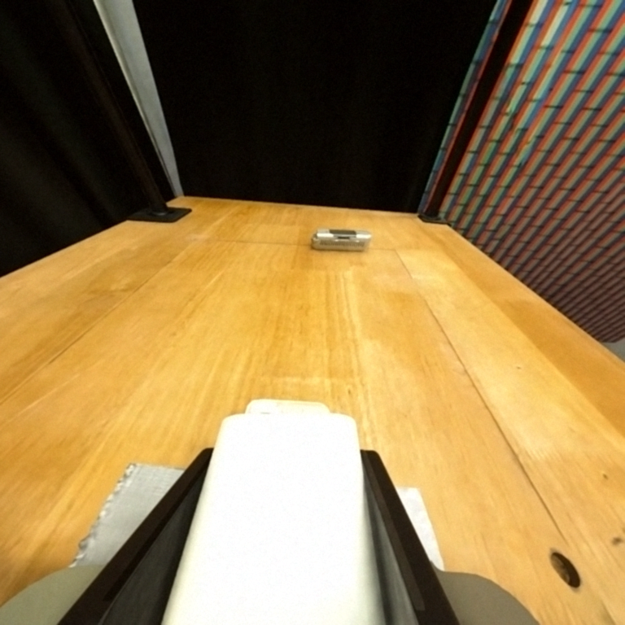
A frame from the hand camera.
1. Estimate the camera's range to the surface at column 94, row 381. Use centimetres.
Approximately 13.1 cm.
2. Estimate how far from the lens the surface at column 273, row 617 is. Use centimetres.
Somewhere near 3.3 cm.
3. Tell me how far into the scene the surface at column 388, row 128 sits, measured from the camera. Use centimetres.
Close to 39.8 cm.
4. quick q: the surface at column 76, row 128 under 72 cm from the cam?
yes
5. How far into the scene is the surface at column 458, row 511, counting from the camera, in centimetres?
I'd say 9.3 cm.
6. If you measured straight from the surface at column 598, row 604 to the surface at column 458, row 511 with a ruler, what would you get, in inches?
Roughly 1.9 in.
